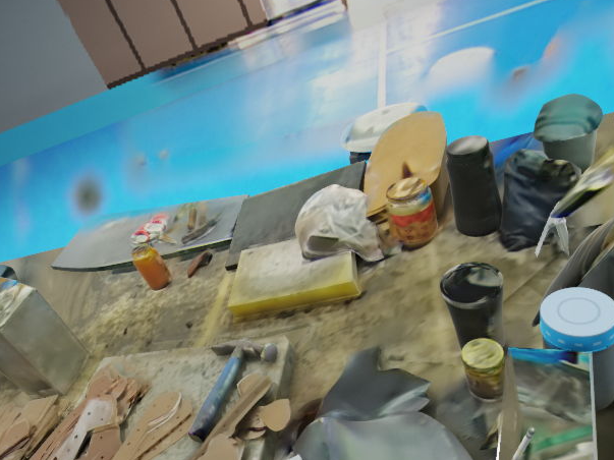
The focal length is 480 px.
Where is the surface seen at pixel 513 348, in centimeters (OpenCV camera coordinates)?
(25.9, 14.9, 60.8)

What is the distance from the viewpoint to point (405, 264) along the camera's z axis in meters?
1.04

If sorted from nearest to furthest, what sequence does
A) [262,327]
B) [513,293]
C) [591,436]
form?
[591,436]
[513,293]
[262,327]

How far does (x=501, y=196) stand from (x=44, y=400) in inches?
43.21

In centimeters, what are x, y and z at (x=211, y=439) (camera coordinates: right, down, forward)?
(-14.9, 32.7, 73.2)

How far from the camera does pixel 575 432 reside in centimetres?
63.0

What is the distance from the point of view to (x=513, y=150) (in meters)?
1.27

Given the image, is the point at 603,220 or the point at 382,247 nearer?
the point at 603,220

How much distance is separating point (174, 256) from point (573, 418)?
1.10 metres

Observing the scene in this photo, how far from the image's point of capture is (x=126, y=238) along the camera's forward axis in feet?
5.32

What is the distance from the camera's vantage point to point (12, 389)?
1.16 metres

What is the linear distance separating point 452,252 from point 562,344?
0.43 metres

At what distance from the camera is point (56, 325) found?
3.548 feet

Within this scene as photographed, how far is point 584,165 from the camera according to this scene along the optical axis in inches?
42.00

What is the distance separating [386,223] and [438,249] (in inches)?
4.96

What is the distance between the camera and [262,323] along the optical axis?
104.2cm

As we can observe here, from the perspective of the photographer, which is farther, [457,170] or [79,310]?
[79,310]
